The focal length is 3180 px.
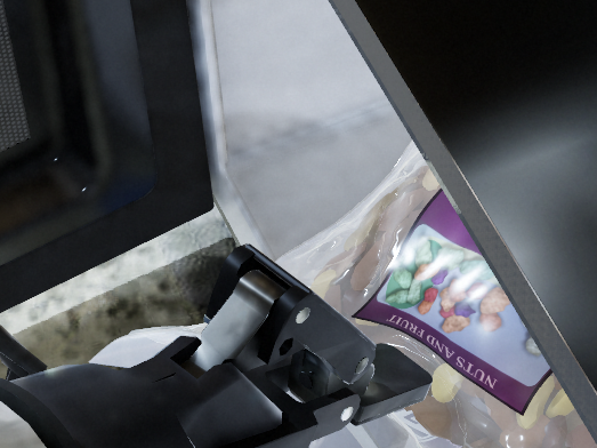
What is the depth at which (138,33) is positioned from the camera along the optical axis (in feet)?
3.393

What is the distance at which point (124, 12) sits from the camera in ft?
3.362

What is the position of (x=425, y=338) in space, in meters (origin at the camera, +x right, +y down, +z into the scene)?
(0.038, 0.034, 0.949)

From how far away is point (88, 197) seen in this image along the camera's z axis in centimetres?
107.7

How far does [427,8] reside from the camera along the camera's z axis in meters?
0.820

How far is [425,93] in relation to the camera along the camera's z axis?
2.630 ft

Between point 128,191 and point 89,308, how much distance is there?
6.7 centimetres

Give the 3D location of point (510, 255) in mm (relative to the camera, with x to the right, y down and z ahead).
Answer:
(51, 8, 767)

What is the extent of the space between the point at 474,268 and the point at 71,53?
166 mm

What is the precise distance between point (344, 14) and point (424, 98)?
0.036 m

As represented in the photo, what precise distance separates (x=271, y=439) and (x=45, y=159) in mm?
250

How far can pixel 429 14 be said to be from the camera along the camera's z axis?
2.686ft

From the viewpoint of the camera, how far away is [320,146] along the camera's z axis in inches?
43.31

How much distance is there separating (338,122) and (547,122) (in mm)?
315

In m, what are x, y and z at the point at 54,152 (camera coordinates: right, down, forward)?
(-0.083, -0.024, 1.078)

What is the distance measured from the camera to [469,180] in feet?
2.568

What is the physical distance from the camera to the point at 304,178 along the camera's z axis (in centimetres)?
109.1
